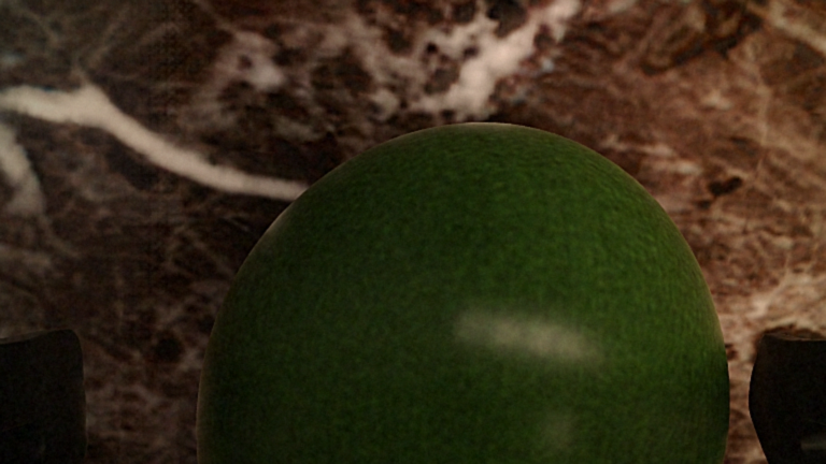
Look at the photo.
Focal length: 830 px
Question: For alignment with pixel (x=173, y=117), how should the TCP move across and up or down in its own frame? Measure in mm. Count left and up as positive.
Answer: 41, 31

Question: How far is pixel (x=14, y=196) from my fingertips? Measure in mm.
Answer: 78

Question: How far above or below the gripper's pointing line does pixel (x=385, y=0) sit in the in-hand camera? Measure in mm. Count up as positive.
Answer: 50

Question: Pixel (x=385, y=0) — how far ahead of the fingertips along the approach axis? Measure in mm.
Answer: 33

Question: What's the approach-axis offset to pixel (x=173, y=117) from the fingertips? Measure in mm.
Answer: 32

Question: What's the lateral misalignment of pixel (x=385, y=0) relative to the jaws? Measure in mm. Count left as positive.
Answer: 6

